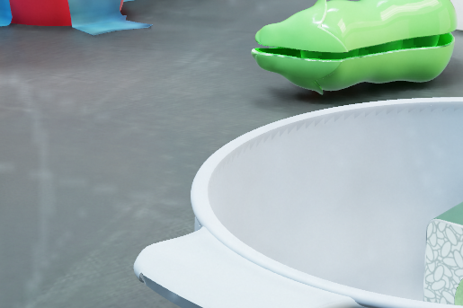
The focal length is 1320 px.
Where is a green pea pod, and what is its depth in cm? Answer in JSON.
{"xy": [411, 20], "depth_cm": 49.1}
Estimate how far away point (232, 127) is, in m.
0.462
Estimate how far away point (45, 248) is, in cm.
36.5
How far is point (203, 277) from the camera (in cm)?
22.4
